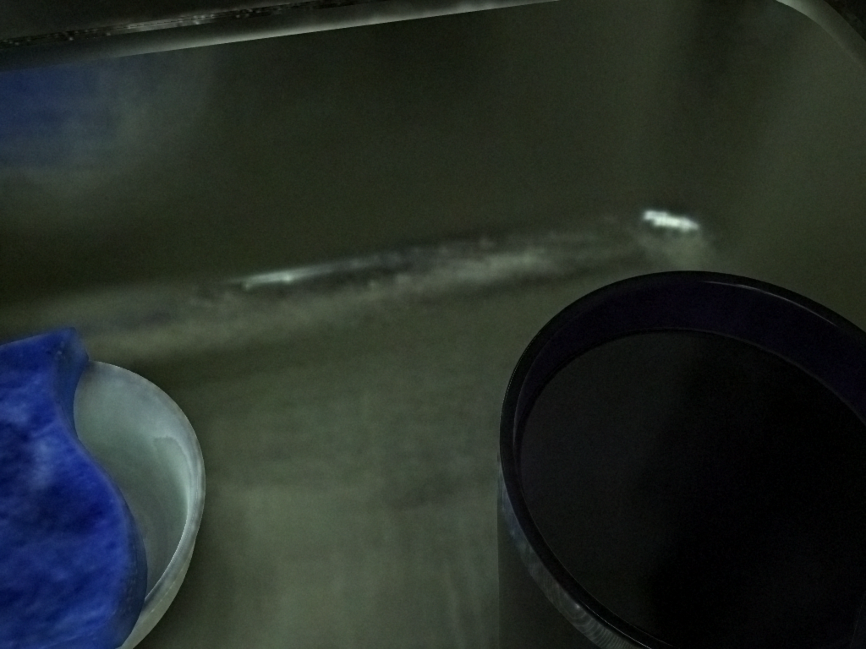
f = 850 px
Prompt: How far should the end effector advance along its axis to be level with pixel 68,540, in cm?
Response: 12.6 cm

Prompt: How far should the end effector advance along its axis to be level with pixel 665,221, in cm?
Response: 31.4 cm

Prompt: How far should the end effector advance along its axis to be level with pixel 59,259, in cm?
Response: 25.8 cm

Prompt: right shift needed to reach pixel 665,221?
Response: yes

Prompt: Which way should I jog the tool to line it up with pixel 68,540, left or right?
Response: left

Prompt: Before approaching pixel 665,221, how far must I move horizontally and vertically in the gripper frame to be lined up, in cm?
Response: right 11.3 cm, down 5.6 cm

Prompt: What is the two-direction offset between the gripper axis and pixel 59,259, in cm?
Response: left 15.0 cm, down 5.6 cm

